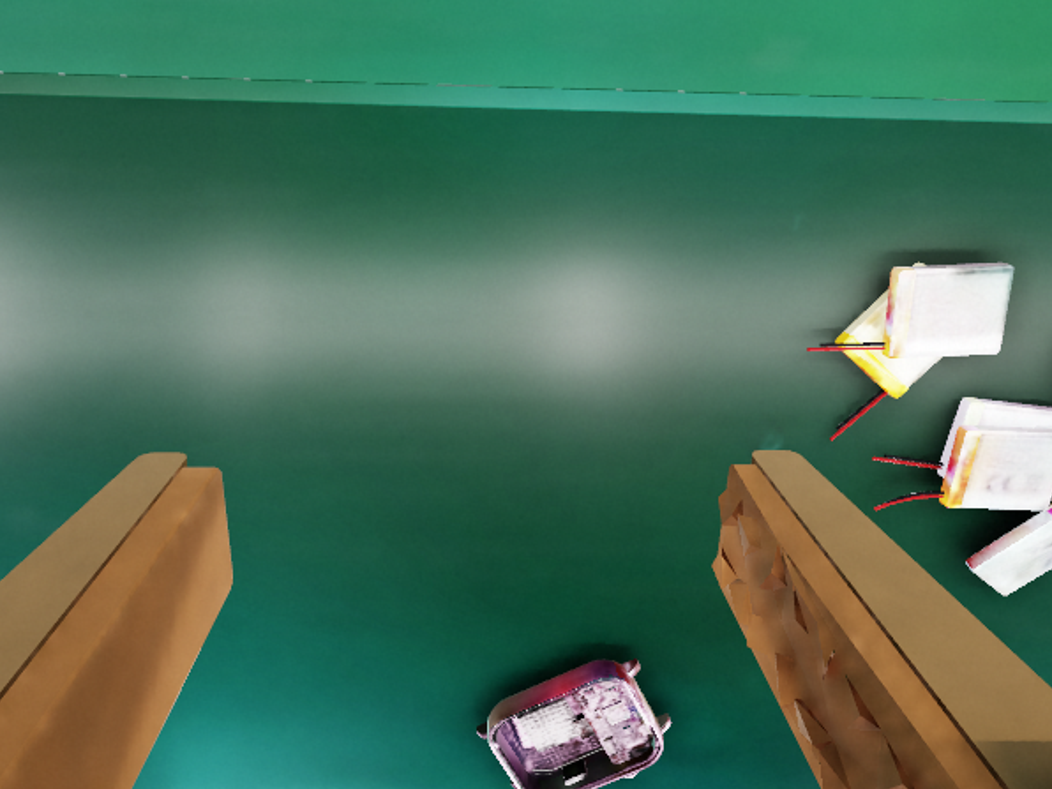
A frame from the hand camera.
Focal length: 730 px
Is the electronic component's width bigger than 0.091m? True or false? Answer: false
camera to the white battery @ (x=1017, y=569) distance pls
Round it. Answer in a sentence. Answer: The white battery @ (x=1017, y=569) lies at roughly 0.19m from the camera.
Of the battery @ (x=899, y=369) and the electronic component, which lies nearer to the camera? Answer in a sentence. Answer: Comparing how far the battery @ (x=899, y=369) and the electronic component are from the camera, the nearer is the battery.
